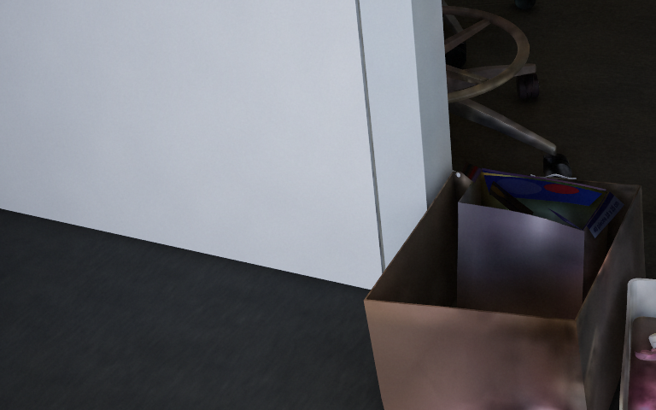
[request] Which of pixel (x=588, y=383) and pixel (x=83, y=314) is at the greater distance from the camera?
[reply] pixel (x=83, y=314)
[request] Which one is less deep in the scene, the swivel chair at (x=463, y=104) or pixel (x=459, y=374)?
[reply] pixel (x=459, y=374)
[request] What's the camera's distance to pixel (x=619, y=303) (m)?
[reply] 2.45
